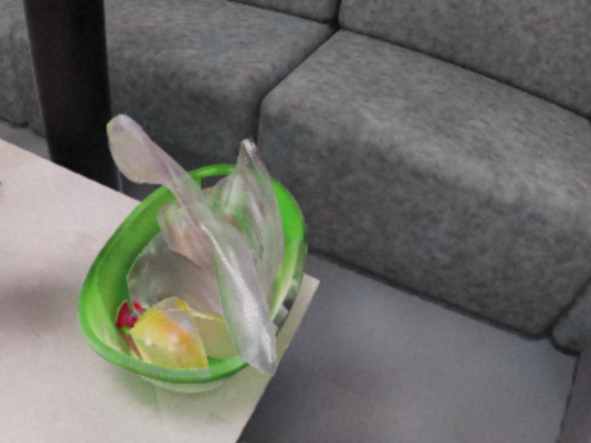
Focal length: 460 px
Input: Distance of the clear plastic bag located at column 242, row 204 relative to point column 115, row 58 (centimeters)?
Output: 87.1 centimeters
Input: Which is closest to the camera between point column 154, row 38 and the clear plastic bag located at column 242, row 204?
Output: the clear plastic bag located at column 242, row 204
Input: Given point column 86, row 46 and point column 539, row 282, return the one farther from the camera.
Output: point column 539, row 282
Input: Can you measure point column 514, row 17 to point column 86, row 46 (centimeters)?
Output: 109.9 centimeters
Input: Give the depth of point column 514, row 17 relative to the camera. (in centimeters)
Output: 110.7 centimeters
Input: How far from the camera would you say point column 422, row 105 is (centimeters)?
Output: 104.4 centimeters
